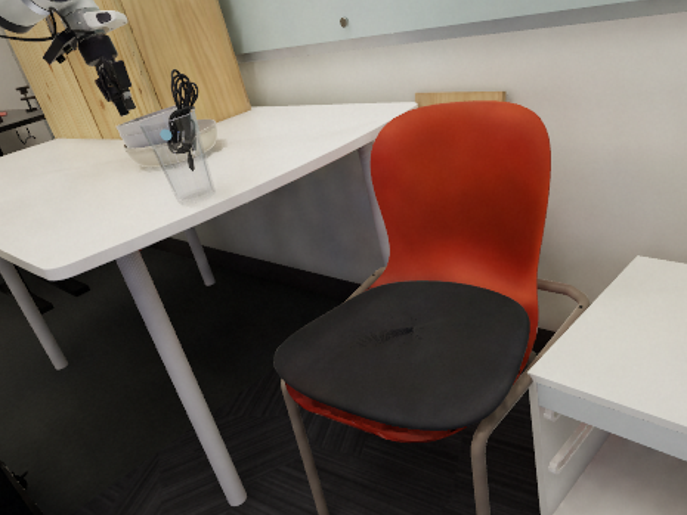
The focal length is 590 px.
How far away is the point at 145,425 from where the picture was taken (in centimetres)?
174.2

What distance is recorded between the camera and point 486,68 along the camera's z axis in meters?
1.328

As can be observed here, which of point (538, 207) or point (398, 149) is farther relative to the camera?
point (398, 149)

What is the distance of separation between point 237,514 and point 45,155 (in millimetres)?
1293

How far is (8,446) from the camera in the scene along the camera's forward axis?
182.0 centimetres

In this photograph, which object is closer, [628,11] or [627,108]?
[628,11]

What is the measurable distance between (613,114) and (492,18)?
32.1cm

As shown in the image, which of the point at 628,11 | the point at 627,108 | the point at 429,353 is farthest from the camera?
the point at 627,108

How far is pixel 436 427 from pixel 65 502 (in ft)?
3.748

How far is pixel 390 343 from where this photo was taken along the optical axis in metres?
1.063

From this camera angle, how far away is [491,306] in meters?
1.081

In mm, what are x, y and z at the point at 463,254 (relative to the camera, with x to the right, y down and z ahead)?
(251, -6, 1210)

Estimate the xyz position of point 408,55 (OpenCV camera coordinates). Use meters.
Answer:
(0.163, -0.497, 1.466)

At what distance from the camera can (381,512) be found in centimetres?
123.8

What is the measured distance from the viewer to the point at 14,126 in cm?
239.1

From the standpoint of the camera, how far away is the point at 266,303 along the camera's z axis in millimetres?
2272

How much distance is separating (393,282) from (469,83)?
511 mm

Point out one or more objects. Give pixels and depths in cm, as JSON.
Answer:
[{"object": "orange chair", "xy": [466, 306], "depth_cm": 110.8}, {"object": "clear cup", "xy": [179, 149], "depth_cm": 101.7}, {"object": "black cable", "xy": [191, 89], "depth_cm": 103.8}]
